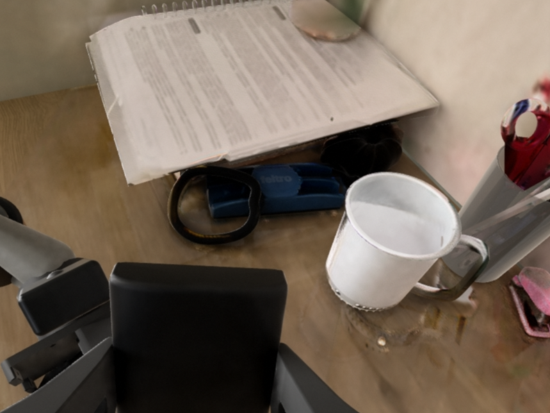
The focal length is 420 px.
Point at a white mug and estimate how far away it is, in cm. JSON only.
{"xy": [377, 228], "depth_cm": 38.9}
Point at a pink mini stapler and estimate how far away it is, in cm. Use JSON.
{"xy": [526, 287], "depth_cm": 37.1}
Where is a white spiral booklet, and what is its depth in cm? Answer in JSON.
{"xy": [175, 113], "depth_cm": 39.0}
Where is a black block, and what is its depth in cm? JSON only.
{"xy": [185, 388], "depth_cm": 10.2}
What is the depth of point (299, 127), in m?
0.387
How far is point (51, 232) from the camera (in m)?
0.410
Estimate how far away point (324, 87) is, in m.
0.427
